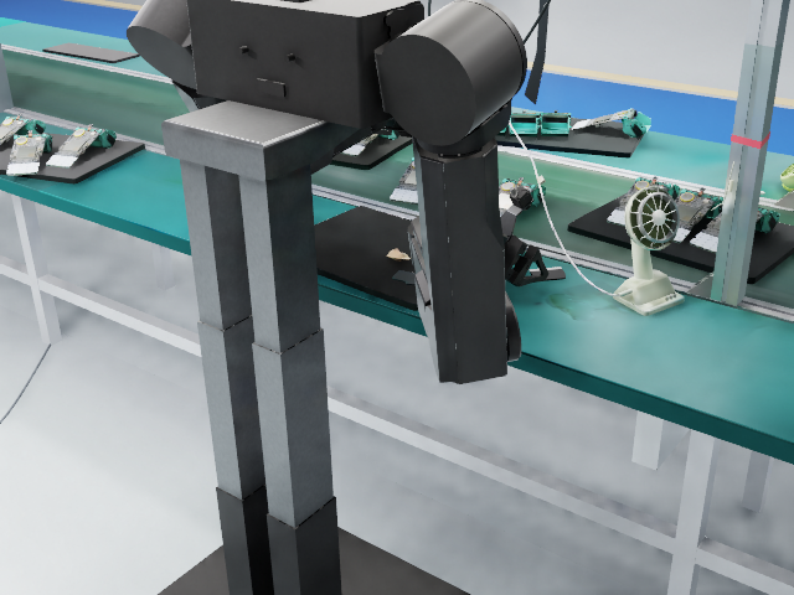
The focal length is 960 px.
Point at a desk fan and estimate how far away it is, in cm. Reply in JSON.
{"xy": [653, 224], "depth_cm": 144.7}
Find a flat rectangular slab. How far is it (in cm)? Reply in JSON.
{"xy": [112, 55], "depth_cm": 306.7}
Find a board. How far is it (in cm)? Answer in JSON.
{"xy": [634, 119], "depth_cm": 219.3}
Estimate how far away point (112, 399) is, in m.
2.59
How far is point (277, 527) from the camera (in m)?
1.24
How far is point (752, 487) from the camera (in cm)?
211.6
